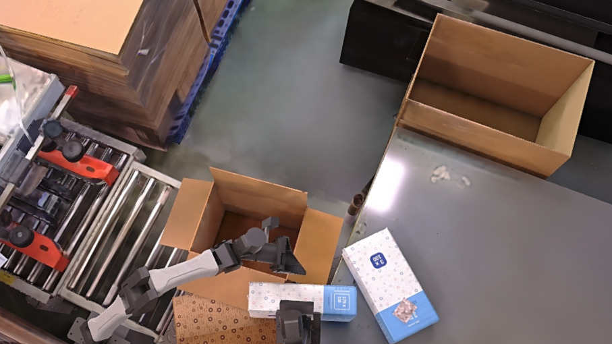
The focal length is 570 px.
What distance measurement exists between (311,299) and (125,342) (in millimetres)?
604

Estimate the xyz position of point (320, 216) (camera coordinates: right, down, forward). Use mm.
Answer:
(45, 146, 1887)

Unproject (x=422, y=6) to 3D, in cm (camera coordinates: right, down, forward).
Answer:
(50.0, -71.9, 253.3)

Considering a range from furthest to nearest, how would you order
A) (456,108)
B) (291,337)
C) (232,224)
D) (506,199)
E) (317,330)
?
(456,108), (232,224), (506,199), (317,330), (291,337)

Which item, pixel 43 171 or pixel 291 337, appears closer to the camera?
pixel 291 337

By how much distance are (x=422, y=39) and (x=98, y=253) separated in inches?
63.66

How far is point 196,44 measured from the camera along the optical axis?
2684 mm

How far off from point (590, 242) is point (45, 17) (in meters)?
1.950

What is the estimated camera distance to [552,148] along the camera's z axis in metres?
2.042

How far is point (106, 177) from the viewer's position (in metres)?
2.154

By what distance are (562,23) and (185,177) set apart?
1.812 meters

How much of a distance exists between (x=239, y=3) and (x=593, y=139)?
6.149 ft

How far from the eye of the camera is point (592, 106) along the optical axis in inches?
103.02

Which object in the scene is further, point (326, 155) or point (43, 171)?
point (326, 155)

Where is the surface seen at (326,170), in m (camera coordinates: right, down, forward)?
(0.096, -0.008, 2.785)

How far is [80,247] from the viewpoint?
2.144 m

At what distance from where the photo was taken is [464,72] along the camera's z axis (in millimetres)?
2258

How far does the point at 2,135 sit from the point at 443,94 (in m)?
1.671

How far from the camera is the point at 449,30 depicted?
208.3cm

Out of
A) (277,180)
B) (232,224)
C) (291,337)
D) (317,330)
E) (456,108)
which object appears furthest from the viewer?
(277,180)

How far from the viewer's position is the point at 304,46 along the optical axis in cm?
303.4

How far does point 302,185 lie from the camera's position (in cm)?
275.6
